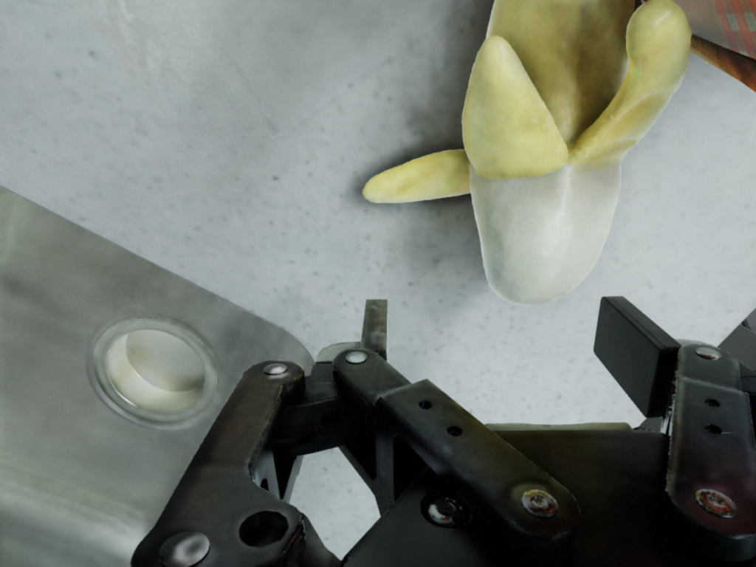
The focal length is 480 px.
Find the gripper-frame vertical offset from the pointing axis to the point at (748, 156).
Up: 49 millimetres.
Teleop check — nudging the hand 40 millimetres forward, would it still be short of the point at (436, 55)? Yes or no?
Yes.
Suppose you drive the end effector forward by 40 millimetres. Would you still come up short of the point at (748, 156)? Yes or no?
Yes.
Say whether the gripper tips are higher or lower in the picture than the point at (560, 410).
Higher.
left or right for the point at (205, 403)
left
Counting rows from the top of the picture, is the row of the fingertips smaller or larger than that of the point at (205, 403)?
Smaller.
